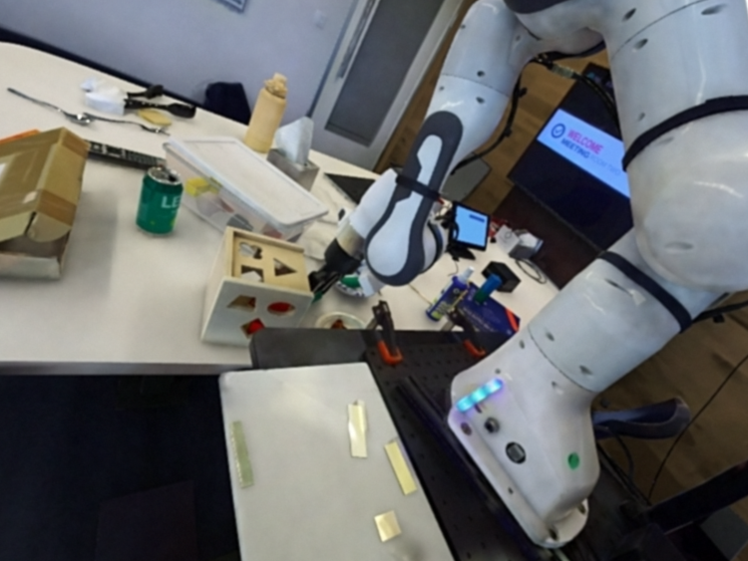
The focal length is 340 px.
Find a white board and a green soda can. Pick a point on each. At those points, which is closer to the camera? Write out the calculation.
White board: at (352, 537), depth ≈ 31.2 cm
Green soda can: at (166, 181), depth ≈ 62.9 cm
Depths: 31.2 < 62.9
Closer to the camera: white board
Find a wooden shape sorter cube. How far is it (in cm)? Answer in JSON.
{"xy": [227, 289], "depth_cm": 50.3}
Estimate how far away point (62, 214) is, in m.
0.474
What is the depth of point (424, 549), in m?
0.337
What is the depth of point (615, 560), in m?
0.424
